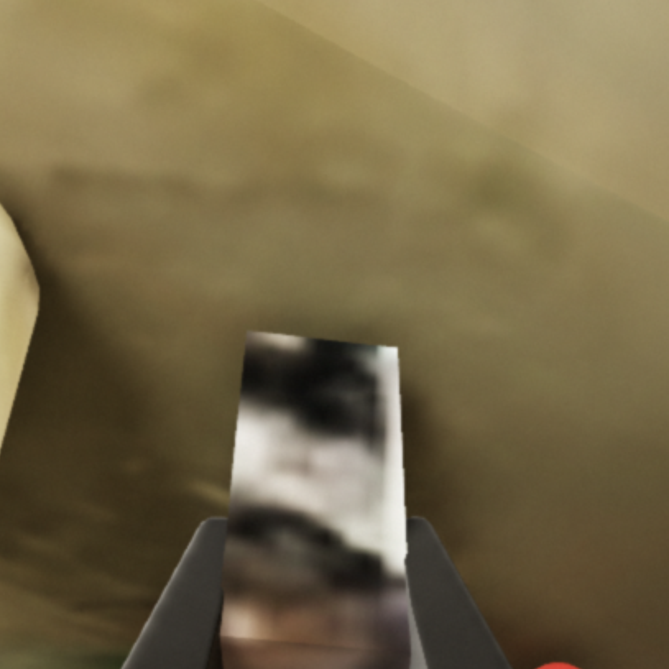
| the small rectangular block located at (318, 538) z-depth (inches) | 4.4 |
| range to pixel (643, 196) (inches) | 5.3 |
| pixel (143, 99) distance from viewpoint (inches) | 4.6 |
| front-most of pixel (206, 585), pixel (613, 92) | pixel (206, 585) |
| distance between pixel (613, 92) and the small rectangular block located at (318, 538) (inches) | 2.4 |
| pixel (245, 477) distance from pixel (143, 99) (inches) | 1.6 |
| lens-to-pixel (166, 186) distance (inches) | 4.8 |
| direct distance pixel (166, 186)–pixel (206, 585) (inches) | 1.7 |
